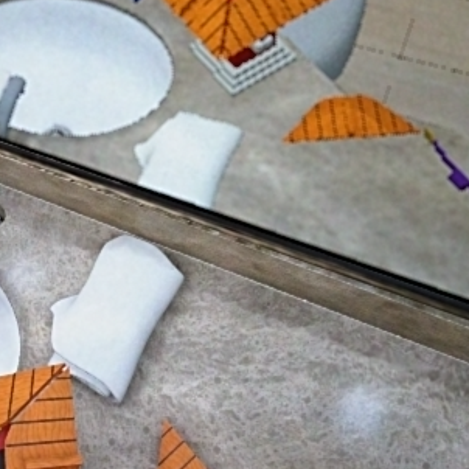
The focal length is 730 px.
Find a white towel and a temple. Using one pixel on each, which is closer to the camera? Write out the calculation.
White towel: pixel (98, 328), depth ≈ 105.1 cm
Temple: pixel (24, 460), depth ≈ 80.8 cm
Comparison: 80.8 < 105.1
Closer: temple
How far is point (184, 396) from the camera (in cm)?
103.6
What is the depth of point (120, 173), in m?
0.978
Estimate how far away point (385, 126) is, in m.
0.644
